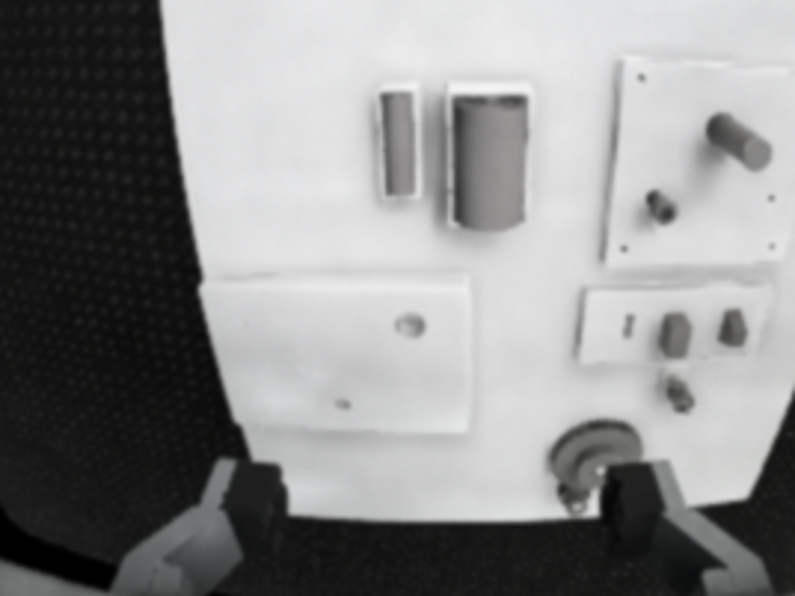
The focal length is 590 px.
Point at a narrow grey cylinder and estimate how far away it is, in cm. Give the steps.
Pixel: (401, 128)
Opposite edges: (398, 92), (398, 198)
Size in the image = 198 − 92 = 106 px
True size ≈ 5.1 cm
Depth = focal length × true size / size in the image = 590 × 5.1 / 106 = 28.4 cm
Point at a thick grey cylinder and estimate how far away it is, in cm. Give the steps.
Pixel: (493, 206)
Opposite edges: (490, 94), (490, 230)
Size in the image = 230 − 94 = 136 px
True size ≈ 6.2 cm
Depth = focal length × true size / size in the image = 590 × 6.2 / 136 = 26.9 cm
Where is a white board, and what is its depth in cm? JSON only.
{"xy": [292, 63], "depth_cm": 27.2}
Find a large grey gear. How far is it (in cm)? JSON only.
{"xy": [591, 446], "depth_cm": 36.2}
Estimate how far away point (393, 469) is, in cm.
38.6
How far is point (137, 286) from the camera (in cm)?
33.3
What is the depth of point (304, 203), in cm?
30.3
